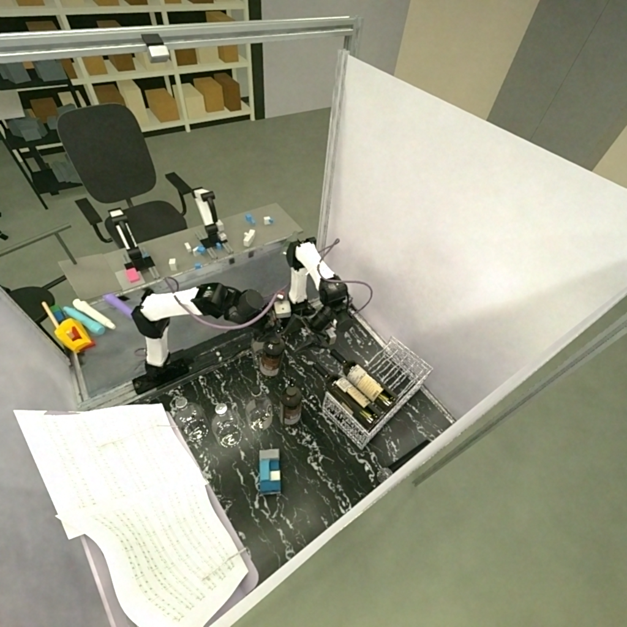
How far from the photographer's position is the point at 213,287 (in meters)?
0.886

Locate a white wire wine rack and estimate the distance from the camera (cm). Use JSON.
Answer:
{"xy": [345, 413], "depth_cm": 113.9}

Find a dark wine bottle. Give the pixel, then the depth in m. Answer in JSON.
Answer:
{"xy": [274, 354], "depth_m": 1.090}

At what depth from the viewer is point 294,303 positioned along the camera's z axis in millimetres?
1399

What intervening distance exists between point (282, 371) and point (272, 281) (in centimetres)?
50.7

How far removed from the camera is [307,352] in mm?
1430

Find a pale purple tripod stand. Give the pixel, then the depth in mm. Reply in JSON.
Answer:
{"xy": [247, 584], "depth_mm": 606}

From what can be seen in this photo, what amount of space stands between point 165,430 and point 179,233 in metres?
1.428

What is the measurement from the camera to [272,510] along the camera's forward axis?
3.458 feet

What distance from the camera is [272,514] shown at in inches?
41.25

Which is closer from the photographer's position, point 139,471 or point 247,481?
point 139,471

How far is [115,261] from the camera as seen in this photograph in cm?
172.1

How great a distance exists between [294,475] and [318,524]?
160 mm

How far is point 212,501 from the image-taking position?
0.675 metres

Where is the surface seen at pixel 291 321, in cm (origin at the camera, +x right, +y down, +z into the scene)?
(-7.6, 2.8, 114.5)

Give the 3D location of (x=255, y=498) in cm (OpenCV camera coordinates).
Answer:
(-18.5, 59.3, 107.2)

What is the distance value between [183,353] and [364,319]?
828 mm

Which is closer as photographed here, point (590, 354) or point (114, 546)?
point (114, 546)

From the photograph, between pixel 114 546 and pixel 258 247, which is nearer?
pixel 114 546

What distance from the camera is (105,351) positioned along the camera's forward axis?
1361 millimetres

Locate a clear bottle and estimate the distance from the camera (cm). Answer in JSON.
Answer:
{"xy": [225, 429], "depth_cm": 104.7}
